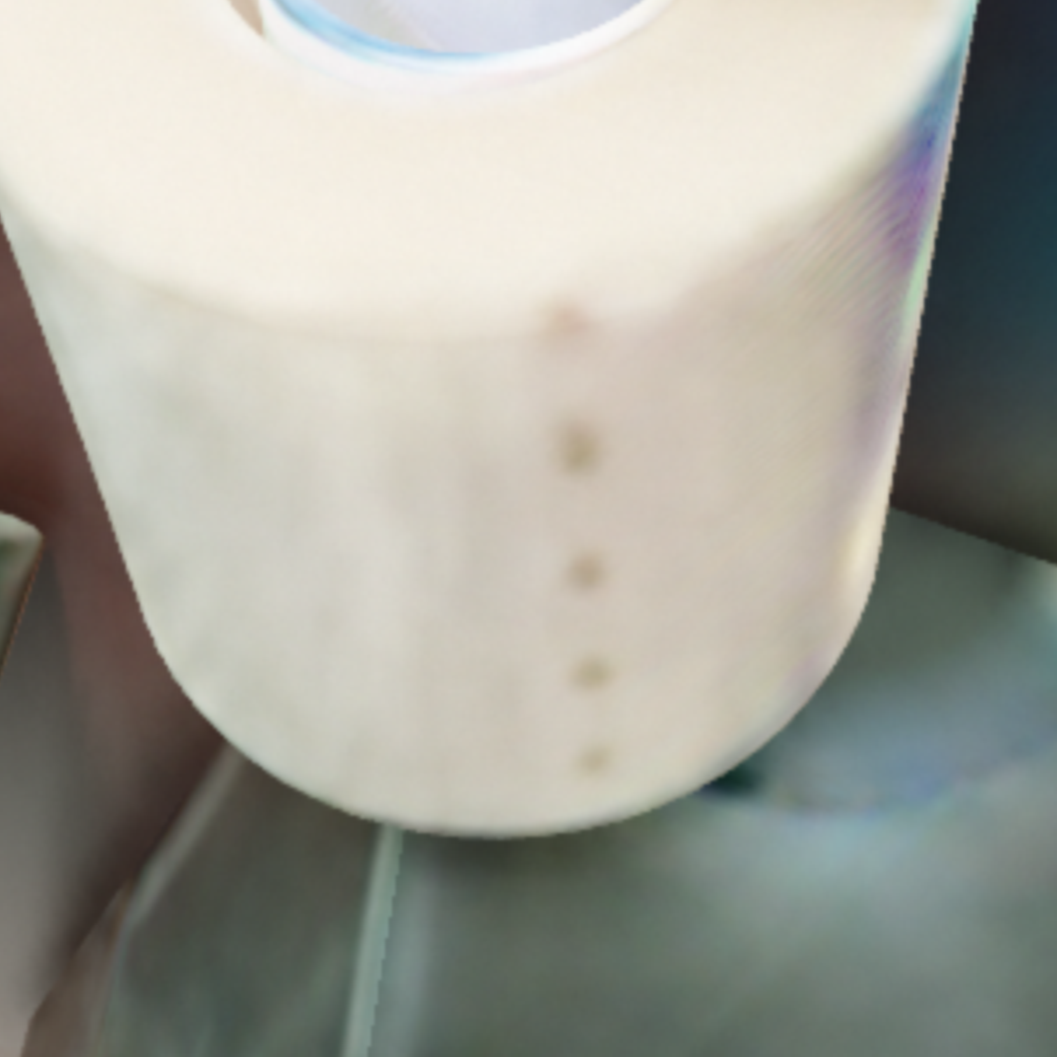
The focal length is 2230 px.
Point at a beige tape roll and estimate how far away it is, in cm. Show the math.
Location: (463, 386)
Opposite edges: (0, 220), (937, 220)
Span in the image = 937 - 0 = 937 px
Real span: about 5.1 cm
Distance from the camera = focal length * real span / span in the image = 2230 * 5.1 / 937 = 12.1 cm
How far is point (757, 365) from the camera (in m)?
0.120
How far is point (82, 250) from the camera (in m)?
0.113
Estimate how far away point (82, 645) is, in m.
0.257
